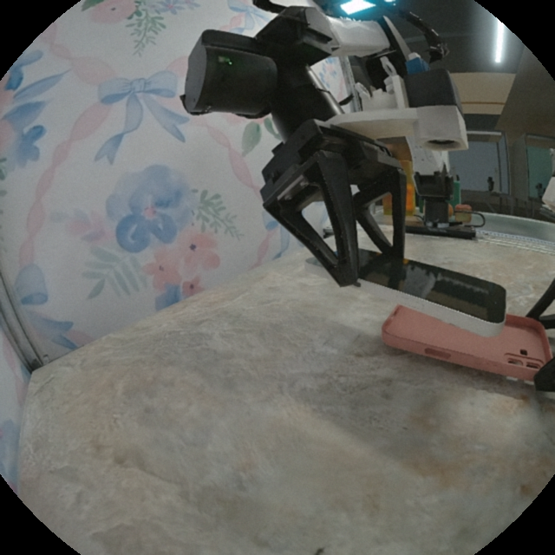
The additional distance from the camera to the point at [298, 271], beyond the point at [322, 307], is 10.9 centimeters.
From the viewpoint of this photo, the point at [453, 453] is 7.2 centimeters away.
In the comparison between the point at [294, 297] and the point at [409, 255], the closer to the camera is the point at [294, 297].
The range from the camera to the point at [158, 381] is 16.3 centimeters.
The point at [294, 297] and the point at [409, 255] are 22.2 centimeters apart.
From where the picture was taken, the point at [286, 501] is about 7.4 centimeters away.
